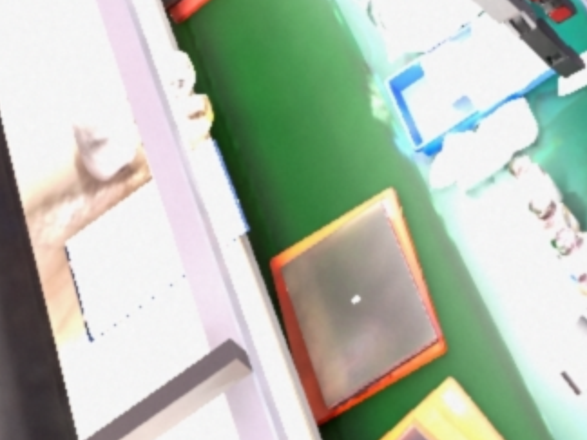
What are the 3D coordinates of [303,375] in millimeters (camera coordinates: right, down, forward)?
(17, 266, 3125)

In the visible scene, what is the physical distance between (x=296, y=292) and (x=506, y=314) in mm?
429

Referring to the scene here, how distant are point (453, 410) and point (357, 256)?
1.287ft

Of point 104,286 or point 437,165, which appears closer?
point 104,286

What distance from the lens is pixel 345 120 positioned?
11.276 ft

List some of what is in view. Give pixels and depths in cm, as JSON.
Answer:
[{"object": "closed grey laptop", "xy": [372, 303], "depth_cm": 309.5}]

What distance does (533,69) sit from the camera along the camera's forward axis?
3.16 metres

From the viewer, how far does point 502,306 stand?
9.737 ft

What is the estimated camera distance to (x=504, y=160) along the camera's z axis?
312.0 centimetres

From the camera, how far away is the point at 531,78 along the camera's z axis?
3.16m

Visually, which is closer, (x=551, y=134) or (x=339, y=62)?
(x=551, y=134)

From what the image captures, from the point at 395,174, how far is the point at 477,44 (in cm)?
27.9

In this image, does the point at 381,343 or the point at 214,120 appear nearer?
the point at 381,343

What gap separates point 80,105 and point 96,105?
0.113 feet

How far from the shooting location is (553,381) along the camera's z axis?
282.9 cm

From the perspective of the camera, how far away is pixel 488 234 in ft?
10.08

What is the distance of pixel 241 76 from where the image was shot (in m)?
3.68

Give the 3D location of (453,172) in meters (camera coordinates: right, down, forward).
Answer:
(0.280, -0.082, 3.170)
